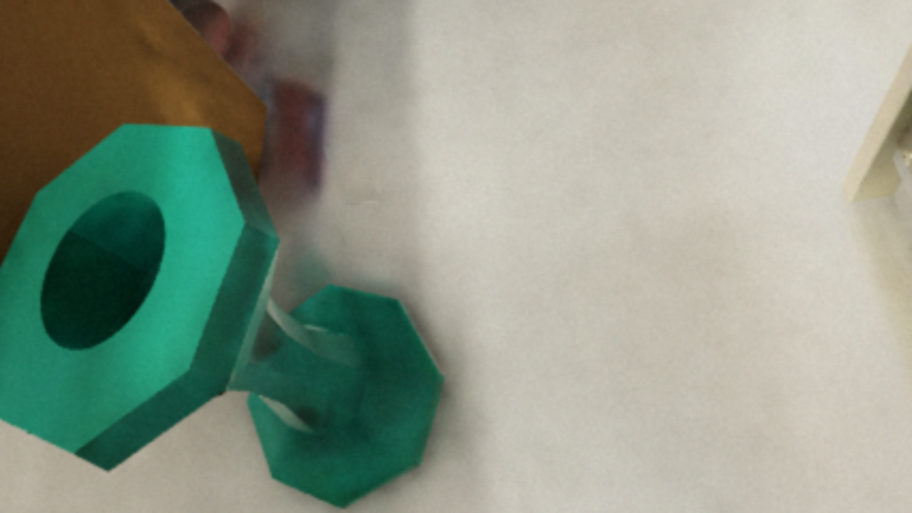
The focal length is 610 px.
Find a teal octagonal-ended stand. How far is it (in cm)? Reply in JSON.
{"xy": [133, 221], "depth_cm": 26.1}
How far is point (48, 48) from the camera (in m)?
0.326
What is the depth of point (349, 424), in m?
0.354
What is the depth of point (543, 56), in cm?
43.8
